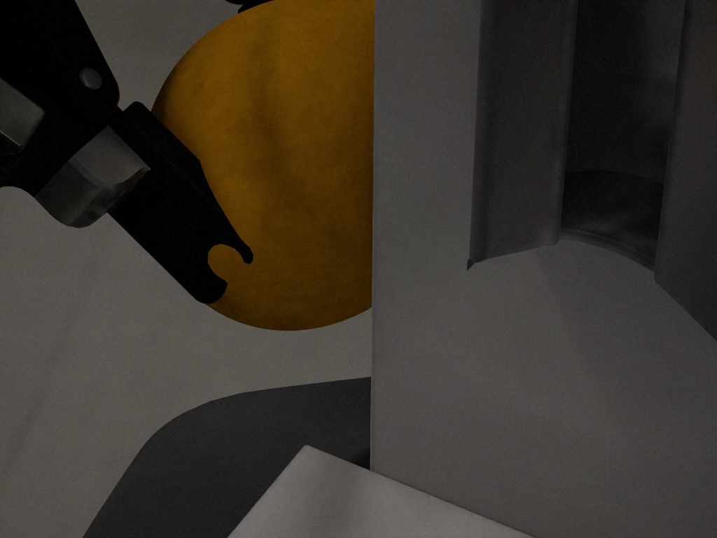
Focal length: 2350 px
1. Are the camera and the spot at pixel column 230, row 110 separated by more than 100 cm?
No.
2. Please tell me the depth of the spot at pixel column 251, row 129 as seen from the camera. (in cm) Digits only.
42.9
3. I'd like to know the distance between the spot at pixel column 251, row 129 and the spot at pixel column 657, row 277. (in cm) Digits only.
12.0
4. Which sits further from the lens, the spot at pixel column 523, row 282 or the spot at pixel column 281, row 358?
spot at pixel column 281, row 358
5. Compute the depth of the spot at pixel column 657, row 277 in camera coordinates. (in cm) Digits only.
32.9
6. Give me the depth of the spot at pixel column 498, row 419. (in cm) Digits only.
39.1
